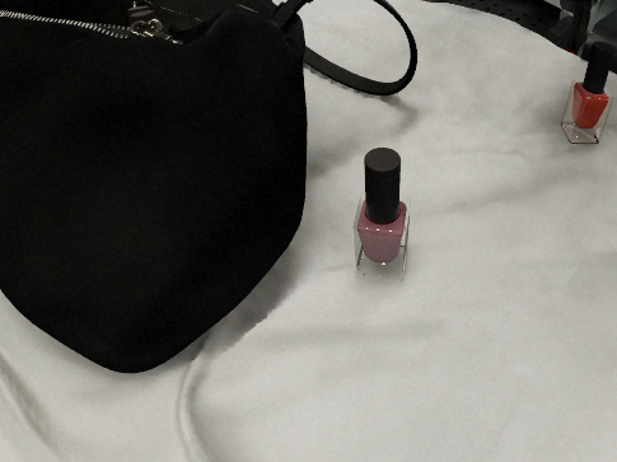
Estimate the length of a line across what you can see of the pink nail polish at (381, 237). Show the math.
Actual span: about 2.8 cm
Endpoints: (353, 235), (408, 239)
Span in the image = sqrt((408 - 353)^2 + (239 - 235)^2) = 55 px
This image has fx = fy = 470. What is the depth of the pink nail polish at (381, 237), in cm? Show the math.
Distance from the camera = focal length * actual span / span in the image = 470 * 2.8 / 55 = 23.9 cm
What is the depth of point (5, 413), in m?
0.203
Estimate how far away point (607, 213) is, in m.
0.267
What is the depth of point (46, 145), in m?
0.169
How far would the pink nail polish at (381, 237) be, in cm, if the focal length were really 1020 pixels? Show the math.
Distance from the camera = focal length * actual span / span in the image = 1020 * 2.8 / 55 = 51.9 cm
